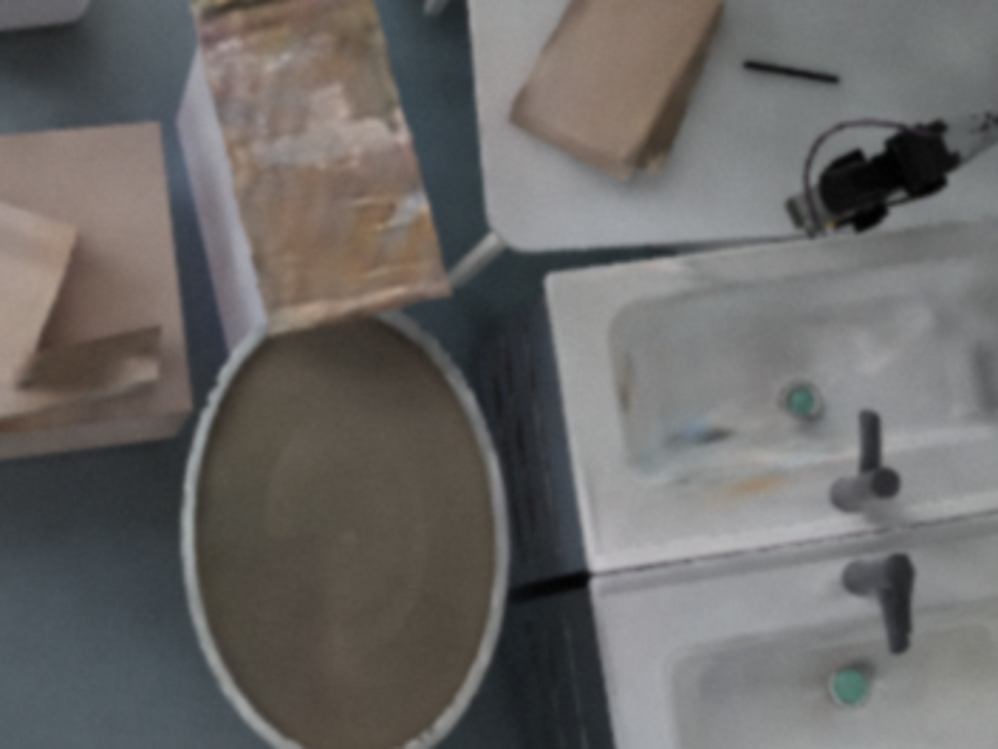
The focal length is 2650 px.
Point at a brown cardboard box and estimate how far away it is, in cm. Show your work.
Location: (637, 91)
Edge pixels: (554, 26), (692, 95)
Size in the image = √((692 − 554)² + (95 − 26)²) = 154 px
True size ≈ 21.3 cm
Distance = focal length × true size / size in the image = 2650 × 21.3 / 154 = 366.5 cm
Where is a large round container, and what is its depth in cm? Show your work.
Location: (385, 496)
Edge pixels: (183, 561), (508, 532)
Size in the image = √((508 − 183)² + (561 − 532)²) = 326 px
True size ≈ 45.6 cm
Distance = focal length × true size / size in the image = 2650 × 45.6 / 326 = 370.7 cm
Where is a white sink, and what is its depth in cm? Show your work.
Location: (756, 445)
Edge pixels: (797, 240), (843, 536)
Size in the image = √((843 − 797)² + (536 − 240)²) = 300 px
True size ≈ 40.4 cm
Distance = focal length × true size / size in the image = 2650 × 40.4 / 300 = 356.9 cm
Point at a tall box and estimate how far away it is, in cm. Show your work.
Location: (335, 244)
Edge pixels: (232, 169), (406, 126)
Size in the image = √((406 − 232)² + (169 − 126)²) = 179 px
True size ≈ 24.9 cm
Distance = focal length × true size / size in the image = 2650 × 24.9 / 179 = 368.6 cm
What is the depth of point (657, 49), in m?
3.616
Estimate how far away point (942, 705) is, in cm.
365.2
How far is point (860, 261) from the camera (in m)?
3.650
